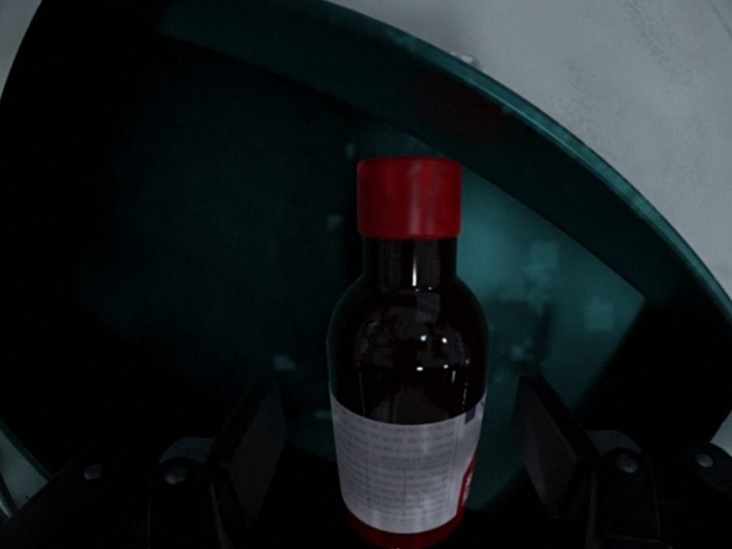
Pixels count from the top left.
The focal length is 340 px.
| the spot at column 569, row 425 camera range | 0.060 m |
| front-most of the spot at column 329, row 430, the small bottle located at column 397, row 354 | the small bottle located at column 397, row 354 |
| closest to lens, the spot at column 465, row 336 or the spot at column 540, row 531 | the spot at column 465, row 336 |
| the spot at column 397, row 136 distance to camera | 0.098 m |
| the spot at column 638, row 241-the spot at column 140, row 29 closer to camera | the spot at column 638, row 241 |
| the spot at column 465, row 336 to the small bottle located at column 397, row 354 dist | 0.016 m |
